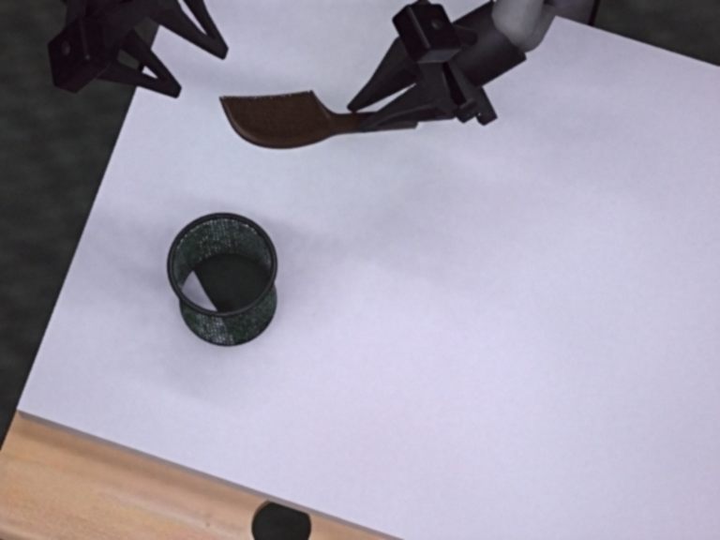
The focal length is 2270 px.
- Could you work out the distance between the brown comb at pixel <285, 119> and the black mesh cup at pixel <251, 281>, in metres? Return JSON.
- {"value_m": 0.20}
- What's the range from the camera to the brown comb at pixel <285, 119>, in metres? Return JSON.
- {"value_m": 1.80}
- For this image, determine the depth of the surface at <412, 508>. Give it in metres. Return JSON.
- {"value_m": 1.89}
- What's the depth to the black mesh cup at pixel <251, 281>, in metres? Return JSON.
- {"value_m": 1.95}
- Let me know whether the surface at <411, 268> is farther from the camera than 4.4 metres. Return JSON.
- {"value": false}
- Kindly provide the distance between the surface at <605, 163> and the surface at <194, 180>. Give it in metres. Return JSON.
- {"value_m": 0.36}
